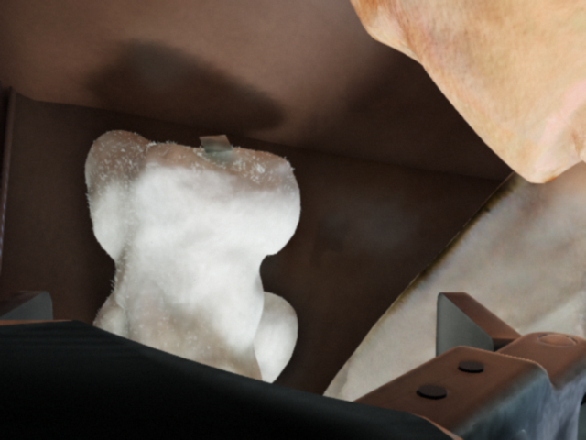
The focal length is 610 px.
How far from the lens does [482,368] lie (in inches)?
2.61

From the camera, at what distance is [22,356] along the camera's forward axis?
0.02m

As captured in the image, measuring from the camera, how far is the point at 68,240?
1.131 ft

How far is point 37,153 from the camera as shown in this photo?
1.165ft

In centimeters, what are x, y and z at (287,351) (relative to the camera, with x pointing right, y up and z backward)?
(-0.3, -6.8, -31.3)

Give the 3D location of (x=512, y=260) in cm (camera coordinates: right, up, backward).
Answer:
(7.7, -1.4, -21.3)

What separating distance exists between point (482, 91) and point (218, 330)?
164 mm

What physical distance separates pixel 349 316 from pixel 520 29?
0.761 ft

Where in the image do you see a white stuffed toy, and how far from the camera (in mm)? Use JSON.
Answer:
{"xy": [196, 225], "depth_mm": 265}

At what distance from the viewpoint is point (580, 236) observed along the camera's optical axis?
189mm

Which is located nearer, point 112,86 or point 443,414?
point 443,414

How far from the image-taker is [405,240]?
1.206 ft

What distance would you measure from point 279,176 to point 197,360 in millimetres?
95

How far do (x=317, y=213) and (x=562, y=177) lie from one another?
0.591 ft

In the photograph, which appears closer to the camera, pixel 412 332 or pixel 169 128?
pixel 412 332

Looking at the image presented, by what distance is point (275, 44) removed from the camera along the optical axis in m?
0.29

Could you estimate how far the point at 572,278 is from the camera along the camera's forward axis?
0.625 feet

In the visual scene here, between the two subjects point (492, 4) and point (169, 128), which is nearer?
point (492, 4)
